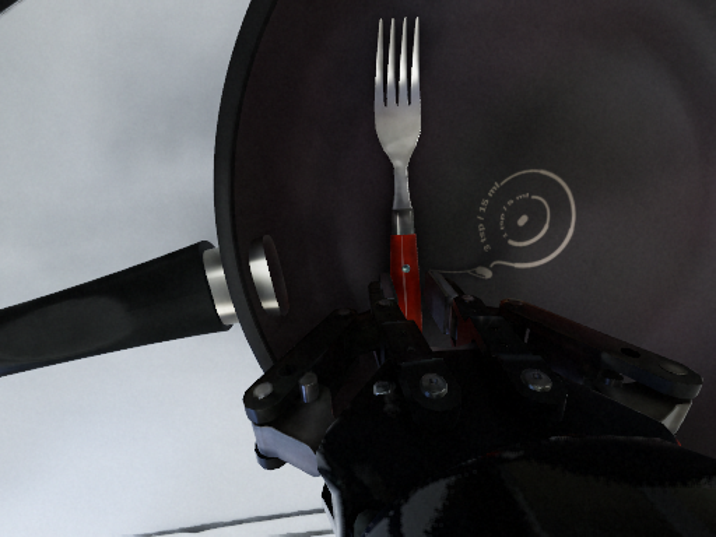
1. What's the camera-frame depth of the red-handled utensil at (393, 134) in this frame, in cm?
15.5 centimeters
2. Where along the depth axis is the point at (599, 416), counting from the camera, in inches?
2.7 inches
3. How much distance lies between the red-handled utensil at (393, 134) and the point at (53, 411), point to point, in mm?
284 millimeters
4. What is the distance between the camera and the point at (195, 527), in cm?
20.5 centimeters
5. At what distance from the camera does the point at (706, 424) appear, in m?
0.152 meters
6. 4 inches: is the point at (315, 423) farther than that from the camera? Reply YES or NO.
NO
